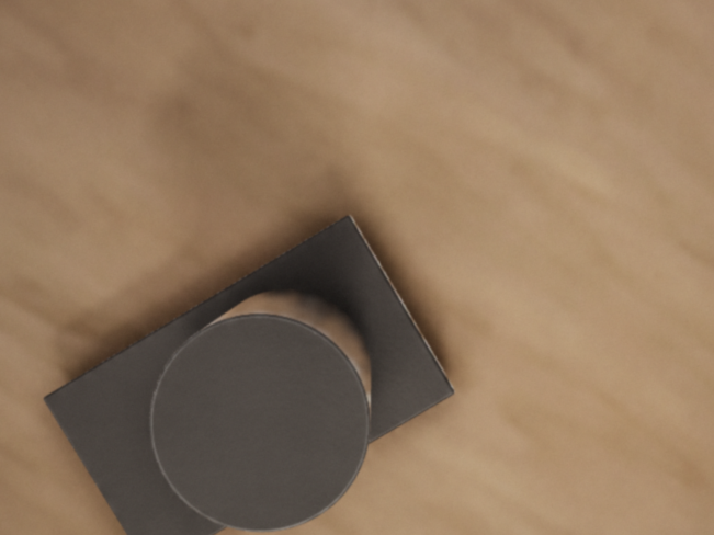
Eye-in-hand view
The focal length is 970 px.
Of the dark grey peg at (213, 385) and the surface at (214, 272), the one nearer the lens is the dark grey peg at (213, 385).
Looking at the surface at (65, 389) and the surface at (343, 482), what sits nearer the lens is the surface at (343, 482).
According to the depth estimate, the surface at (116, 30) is 220 millimeters from the camera.
